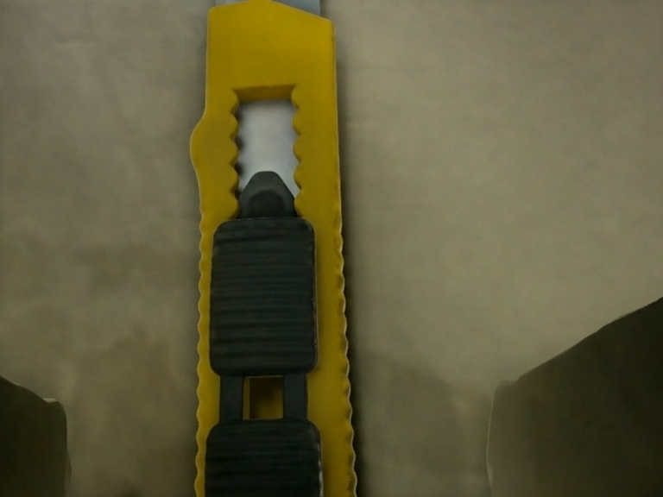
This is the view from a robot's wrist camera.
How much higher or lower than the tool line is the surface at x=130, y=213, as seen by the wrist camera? 5 mm up
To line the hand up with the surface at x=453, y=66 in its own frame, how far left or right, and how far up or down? 27 mm right, 24 mm up
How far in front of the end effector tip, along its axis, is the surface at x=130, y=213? 38 mm
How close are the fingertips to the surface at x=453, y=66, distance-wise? 67 mm
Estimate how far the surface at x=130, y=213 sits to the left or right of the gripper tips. 25 mm left
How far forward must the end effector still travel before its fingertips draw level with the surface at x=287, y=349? 12 mm
